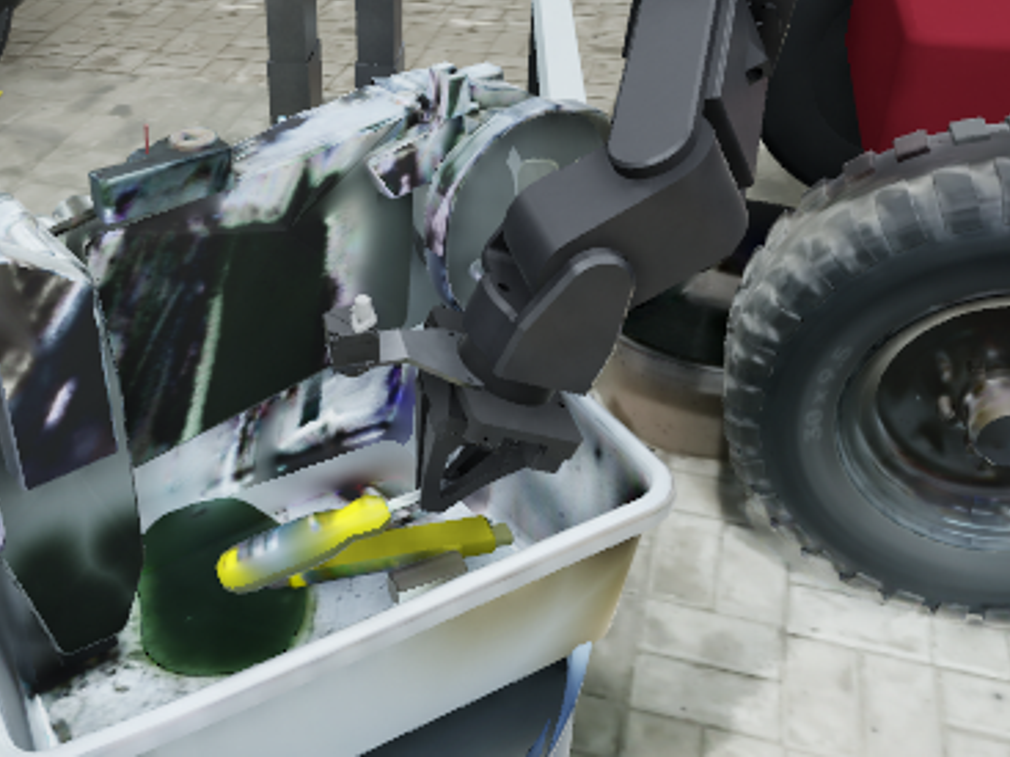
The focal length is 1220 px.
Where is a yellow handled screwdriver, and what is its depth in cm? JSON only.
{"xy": [312, 546], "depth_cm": 69.1}
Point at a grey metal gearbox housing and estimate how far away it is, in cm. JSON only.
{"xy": [147, 323], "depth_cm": 66.4}
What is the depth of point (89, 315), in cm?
57.4
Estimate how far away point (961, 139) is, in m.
1.578
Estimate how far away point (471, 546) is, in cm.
76.7
